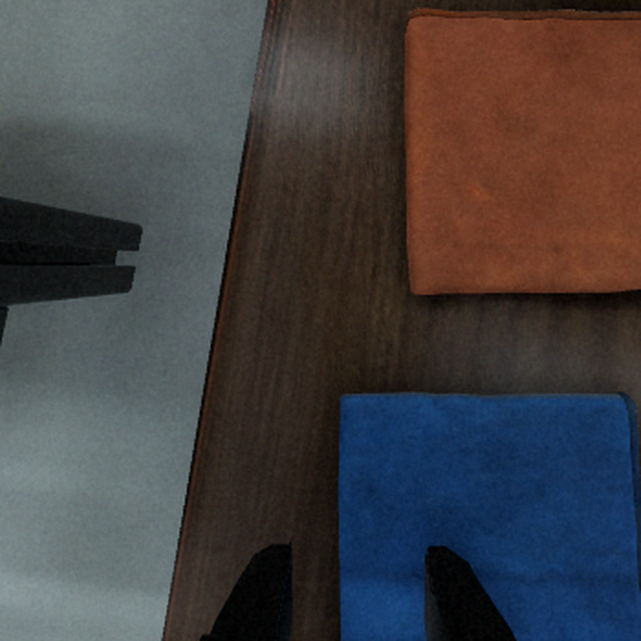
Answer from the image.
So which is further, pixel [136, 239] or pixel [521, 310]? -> pixel [136, 239]
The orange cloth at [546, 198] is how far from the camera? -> 0.140 m
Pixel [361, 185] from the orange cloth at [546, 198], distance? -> 0.067 m
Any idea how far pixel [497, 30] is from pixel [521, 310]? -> 0.103 m
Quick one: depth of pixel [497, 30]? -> 0.130 m
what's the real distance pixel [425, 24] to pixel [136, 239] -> 0.188 m
